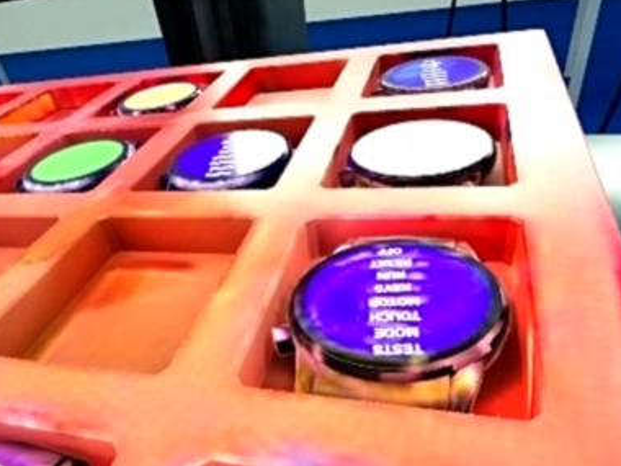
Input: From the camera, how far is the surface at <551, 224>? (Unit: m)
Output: 0.109 m.
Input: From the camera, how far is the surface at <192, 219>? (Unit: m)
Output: 0.133 m.
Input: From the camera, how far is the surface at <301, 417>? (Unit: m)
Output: 0.071 m.
